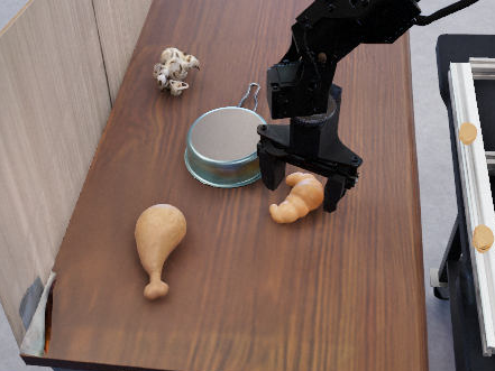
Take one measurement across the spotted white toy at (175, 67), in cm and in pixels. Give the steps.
Real span ≈ 5.6 cm
Edge pixels: (160, 91), (186, 52)
Span in pixels = √((186 - 160)² + (91 - 52)²) = 47 px
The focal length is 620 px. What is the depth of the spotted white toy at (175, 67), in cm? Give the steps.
Distance = focal length · real span / span in pixels = 620 · 5.6 / 47 = 73.9 cm
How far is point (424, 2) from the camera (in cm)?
200.4
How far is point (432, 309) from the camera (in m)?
1.325
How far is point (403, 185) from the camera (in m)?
0.623
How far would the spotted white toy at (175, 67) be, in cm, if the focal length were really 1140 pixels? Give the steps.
Distance = focal length · real span / span in pixels = 1140 · 5.6 / 47 = 135.8 cm
